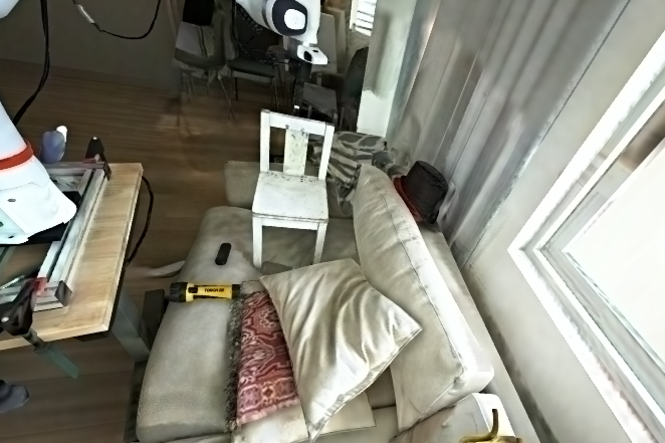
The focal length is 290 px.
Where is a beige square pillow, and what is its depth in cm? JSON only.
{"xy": [327, 325], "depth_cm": 78.6}
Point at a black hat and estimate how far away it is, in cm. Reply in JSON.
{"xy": [431, 189], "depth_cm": 103.9}
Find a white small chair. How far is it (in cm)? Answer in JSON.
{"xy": [282, 190], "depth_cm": 112.4}
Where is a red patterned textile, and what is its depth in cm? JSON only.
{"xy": [258, 383], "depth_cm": 73.9}
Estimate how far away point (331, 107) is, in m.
2.216
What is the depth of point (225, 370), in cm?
87.1
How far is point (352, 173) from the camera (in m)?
1.327
